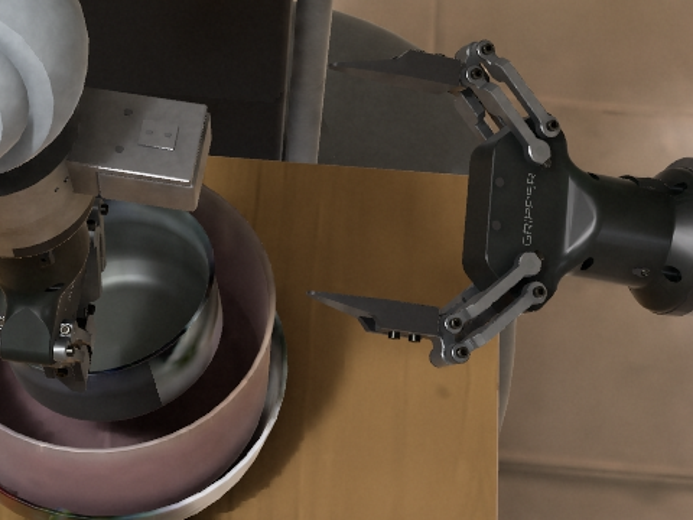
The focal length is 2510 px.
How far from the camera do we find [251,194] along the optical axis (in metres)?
1.48

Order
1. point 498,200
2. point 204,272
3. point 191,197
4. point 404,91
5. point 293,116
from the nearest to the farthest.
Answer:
1. point 191,197
2. point 498,200
3. point 204,272
4. point 293,116
5. point 404,91

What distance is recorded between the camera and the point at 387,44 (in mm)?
2190

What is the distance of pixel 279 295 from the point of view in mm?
1440

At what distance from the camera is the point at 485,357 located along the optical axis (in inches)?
56.14

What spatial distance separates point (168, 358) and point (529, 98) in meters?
0.25

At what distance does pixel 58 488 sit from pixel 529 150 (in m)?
0.33

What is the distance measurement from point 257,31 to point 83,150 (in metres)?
0.58

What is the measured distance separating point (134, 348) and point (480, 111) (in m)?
0.28

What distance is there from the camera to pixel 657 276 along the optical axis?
116.3 centimetres

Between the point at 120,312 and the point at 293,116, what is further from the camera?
the point at 293,116

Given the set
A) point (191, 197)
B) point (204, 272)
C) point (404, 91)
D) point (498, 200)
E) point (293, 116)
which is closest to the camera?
point (191, 197)

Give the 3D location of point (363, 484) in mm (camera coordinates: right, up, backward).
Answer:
(9, -123, -1376)

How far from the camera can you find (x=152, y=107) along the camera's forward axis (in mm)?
1064

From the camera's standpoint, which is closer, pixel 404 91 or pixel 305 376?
pixel 305 376

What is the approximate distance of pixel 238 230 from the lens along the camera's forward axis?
1349 mm

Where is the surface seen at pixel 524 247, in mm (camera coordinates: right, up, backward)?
(81, 6, -1137)

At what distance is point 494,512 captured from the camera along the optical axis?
4.499 ft

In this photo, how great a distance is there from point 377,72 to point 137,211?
25.7cm

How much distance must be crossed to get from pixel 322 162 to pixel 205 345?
720mm

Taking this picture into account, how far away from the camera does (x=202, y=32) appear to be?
5.358 ft

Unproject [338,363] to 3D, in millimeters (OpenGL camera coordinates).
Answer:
(-4, -58, -1418)

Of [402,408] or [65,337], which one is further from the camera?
[402,408]
